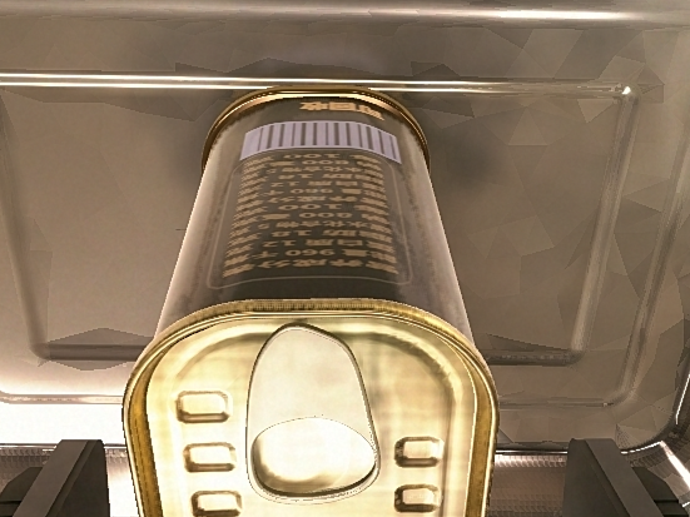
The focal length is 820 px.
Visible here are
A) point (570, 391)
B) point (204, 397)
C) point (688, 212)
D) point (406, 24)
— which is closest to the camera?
point (204, 397)

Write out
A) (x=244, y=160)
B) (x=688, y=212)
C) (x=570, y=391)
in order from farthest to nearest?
(x=570, y=391), (x=688, y=212), (x=244, y=160)

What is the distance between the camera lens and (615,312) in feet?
0.71

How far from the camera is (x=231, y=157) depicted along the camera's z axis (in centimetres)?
16.1

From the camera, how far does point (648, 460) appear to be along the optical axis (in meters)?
0.24

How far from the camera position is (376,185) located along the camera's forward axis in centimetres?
14.3

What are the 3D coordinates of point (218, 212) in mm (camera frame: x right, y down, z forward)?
(-22, -8, 140)

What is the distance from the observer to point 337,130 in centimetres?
16.3

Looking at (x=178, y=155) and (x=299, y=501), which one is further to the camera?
(x=178, y=155)

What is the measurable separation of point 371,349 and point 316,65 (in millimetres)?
88

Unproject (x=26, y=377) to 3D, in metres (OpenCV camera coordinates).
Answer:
(-0.088, 0.033, 0.224)

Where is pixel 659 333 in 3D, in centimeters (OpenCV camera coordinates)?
(8.5, 2.0, 22.2)

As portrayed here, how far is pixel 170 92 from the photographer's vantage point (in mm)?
185

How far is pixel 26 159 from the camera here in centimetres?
19.3

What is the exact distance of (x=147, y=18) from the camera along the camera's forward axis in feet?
0.57

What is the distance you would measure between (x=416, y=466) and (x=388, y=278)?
3.0cm

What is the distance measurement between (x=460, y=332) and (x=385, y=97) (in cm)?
8.5

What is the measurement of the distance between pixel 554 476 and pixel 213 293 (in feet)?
0.52

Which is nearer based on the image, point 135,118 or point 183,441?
point 183,441

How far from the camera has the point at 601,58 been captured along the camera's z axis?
7.18 inches

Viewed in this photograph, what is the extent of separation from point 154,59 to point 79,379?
95mm

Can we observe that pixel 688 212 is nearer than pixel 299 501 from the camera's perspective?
No

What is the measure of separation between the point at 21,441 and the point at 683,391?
190mm
